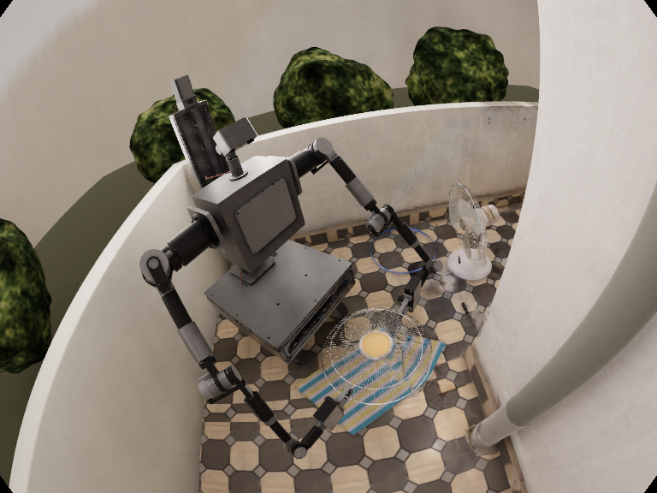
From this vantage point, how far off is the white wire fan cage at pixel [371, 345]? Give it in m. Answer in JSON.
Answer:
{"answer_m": 0.987}
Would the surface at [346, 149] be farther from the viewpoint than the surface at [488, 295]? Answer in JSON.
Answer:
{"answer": true}
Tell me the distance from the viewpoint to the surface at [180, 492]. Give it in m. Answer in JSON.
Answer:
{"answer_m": 0.688}
